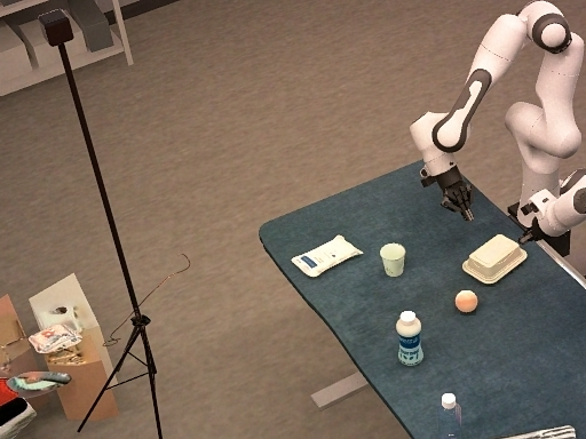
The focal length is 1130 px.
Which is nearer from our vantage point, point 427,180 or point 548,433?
point 548,433

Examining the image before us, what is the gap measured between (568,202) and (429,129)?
550 millimetres

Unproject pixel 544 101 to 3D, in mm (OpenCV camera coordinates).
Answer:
(728, -343, 3281)

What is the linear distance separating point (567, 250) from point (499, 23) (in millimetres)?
843

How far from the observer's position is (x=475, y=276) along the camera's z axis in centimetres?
340.3

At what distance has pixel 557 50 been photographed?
318.4 centimetres

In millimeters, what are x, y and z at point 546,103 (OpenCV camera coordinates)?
(734, -336, 3278)

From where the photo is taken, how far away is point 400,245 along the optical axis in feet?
11.325

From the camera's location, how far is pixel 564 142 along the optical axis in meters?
3.267

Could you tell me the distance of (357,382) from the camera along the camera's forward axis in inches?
161.77

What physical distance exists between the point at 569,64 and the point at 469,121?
326 millimetres

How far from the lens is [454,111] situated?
127.19 inches

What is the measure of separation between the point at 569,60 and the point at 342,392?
1508 mm

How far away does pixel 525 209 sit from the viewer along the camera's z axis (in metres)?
3.094

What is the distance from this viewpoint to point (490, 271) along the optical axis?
11.054 feet

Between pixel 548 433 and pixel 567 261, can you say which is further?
pixel 567 261

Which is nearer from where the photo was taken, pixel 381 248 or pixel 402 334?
pixel 402 334
